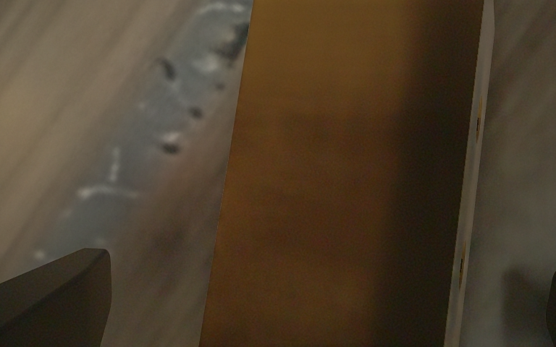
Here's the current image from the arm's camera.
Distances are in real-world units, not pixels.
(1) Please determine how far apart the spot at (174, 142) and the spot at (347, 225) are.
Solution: 0.072 m
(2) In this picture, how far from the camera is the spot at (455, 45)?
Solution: 0.106 m
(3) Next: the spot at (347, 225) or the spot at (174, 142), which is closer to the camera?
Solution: The spot at (347, 225)
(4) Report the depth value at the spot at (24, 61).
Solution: 0.187 m
